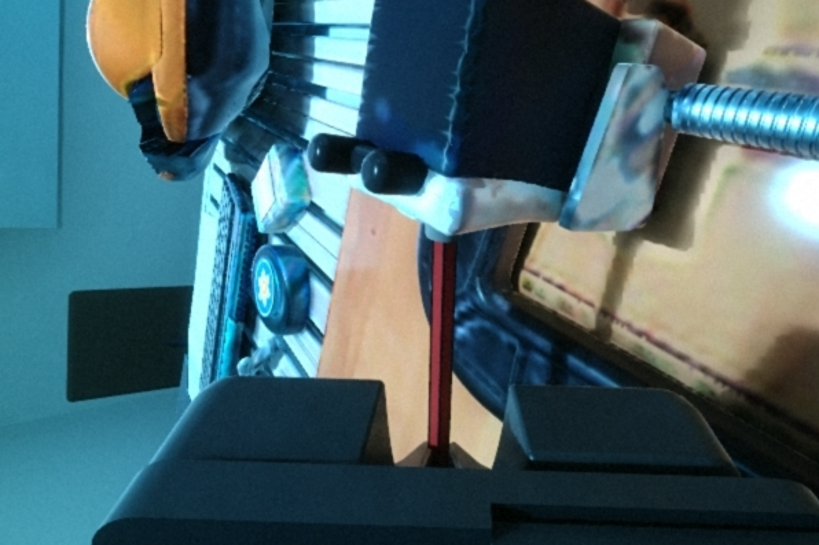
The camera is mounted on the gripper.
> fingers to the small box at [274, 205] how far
11 inches
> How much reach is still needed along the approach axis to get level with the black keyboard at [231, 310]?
11 inches
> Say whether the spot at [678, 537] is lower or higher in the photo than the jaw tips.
lower
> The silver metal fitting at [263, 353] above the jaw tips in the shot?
yes
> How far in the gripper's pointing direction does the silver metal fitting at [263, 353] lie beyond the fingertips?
8 inches
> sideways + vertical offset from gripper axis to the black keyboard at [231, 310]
left 8 inches / down 5 inches
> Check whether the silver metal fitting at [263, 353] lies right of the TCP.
no
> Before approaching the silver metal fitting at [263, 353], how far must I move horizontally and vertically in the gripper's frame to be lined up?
left 6 inches / down 5 inches
